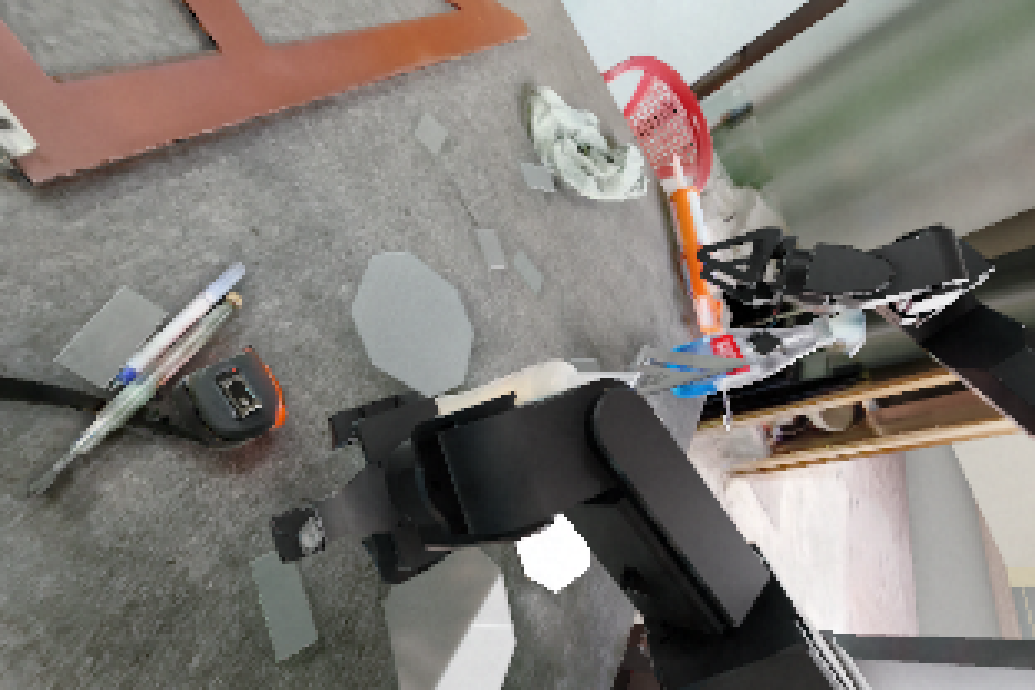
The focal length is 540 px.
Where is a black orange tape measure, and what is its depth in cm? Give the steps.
Pixel: (230, 419)
Endpoints: (188, 375), (223, 450)
Span in pixels = √((223 − 188)² + (450 − 375)²) = 83 px
Real span ≈ 5.5 cm
Distance = focal length × real span / span in pixels = 540 × 5.5 / 83 = 35.8 cm
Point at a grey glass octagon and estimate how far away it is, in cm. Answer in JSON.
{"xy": [432, 326], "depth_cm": 56.3}
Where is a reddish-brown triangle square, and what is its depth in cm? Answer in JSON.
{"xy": [1, 114], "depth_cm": 33.7}
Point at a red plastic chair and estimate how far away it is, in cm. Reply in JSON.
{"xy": [648, 64], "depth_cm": 170.5}
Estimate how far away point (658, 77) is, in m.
1.722
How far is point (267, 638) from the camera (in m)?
0.381
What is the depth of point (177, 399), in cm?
37.1
